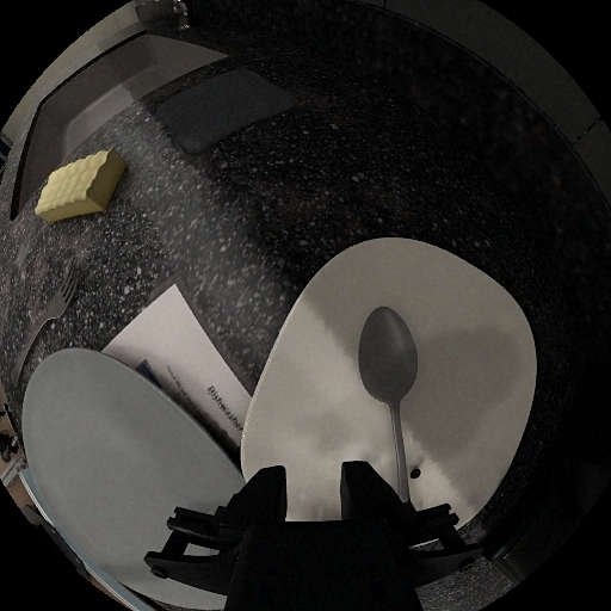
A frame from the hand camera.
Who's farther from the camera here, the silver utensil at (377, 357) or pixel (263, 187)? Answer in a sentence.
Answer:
Of the silver utensil at (377, 357) and pixel (263, 187), the one with the larger depth is pixel (263, 187).
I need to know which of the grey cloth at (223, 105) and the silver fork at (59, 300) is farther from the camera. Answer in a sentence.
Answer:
Of the grey cloth at (223, 105) and the silver fork at (59, 300), the one farther from the camera is the grey cloth.
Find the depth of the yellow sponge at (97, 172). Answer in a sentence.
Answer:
Measured from the camera, the yellow sponge at (97, 172) is 0.127 meters away.
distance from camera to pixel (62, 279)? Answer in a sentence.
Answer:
By my estimate, pixel (62, 279) is 0.140 meters from the camera.
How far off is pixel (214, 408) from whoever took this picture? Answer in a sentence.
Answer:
Looking through the camera, pixel (214, 408) is about 0.134 meters away.
